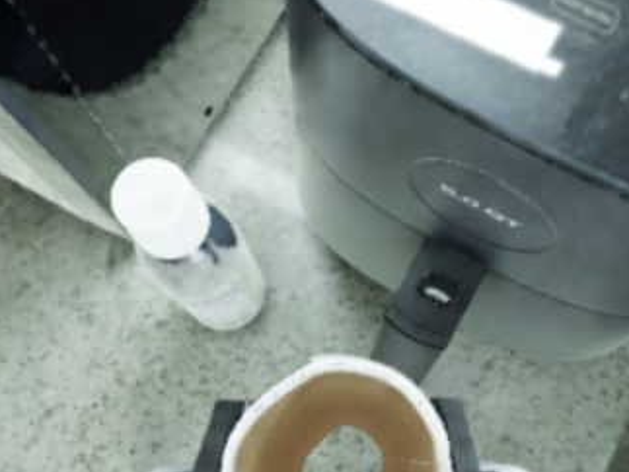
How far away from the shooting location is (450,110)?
0.262m

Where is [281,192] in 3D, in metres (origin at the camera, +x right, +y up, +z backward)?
(-0.023, 0.031, -0.555)

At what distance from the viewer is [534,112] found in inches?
9.94

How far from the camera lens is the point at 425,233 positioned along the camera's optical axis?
37.9 centimetres

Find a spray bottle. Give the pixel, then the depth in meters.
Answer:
(221,295), 0.429 meters

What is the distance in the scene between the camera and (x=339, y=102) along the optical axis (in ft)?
1.037

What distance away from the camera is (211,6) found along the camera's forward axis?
462 millimetres

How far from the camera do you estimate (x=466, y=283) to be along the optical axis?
372 mm

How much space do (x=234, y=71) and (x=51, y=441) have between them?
27.4 cm

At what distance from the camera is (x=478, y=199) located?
0.314m

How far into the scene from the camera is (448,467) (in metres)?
0.148

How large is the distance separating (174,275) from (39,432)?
205mm

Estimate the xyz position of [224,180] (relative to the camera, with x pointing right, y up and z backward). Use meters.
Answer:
(-0.063, 0.039, -0.560)

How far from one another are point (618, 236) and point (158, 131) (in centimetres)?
29.2
